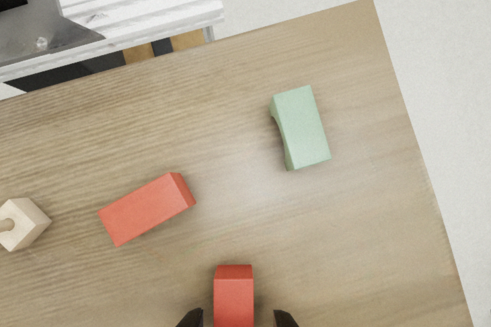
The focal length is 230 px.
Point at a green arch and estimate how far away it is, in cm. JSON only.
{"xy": [298, 145], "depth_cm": 17.3}
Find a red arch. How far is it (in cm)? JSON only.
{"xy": [138, 205], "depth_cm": 16.8}
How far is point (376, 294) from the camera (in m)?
0.202
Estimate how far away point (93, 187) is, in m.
0.199
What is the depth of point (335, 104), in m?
0.205
